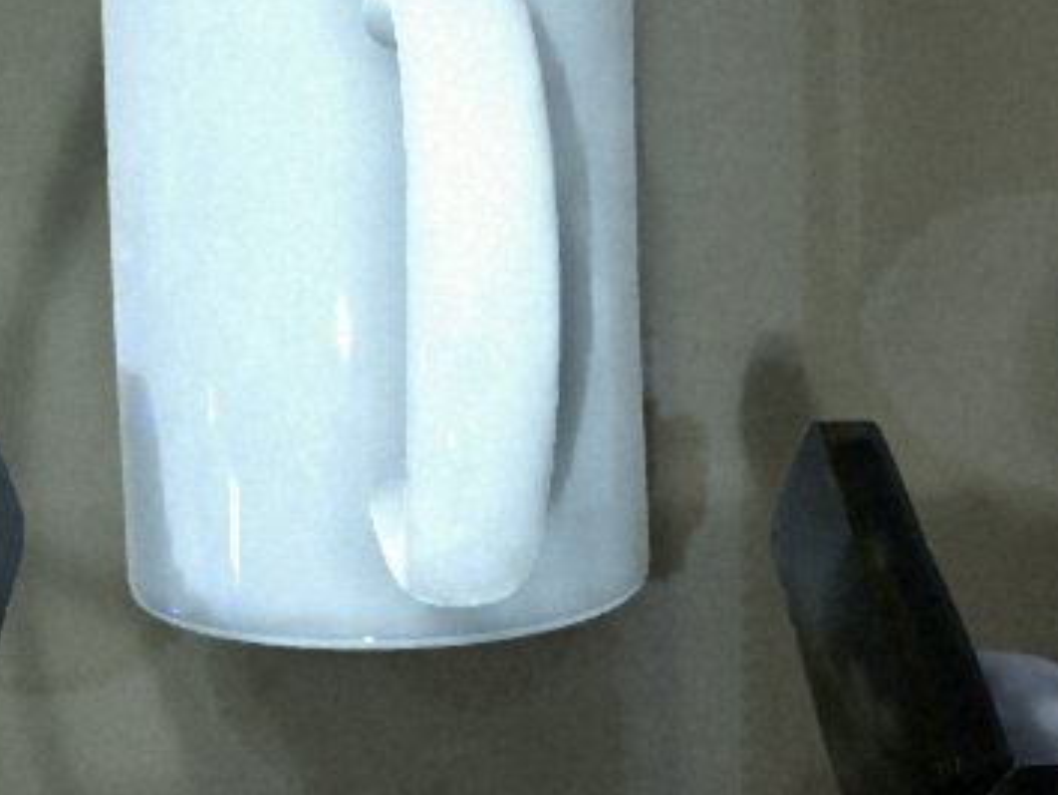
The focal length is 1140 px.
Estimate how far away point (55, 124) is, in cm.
22.6
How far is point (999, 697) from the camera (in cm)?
9.9
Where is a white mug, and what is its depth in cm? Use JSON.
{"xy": [354, 470], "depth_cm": 14.1}
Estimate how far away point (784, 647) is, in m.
0.22
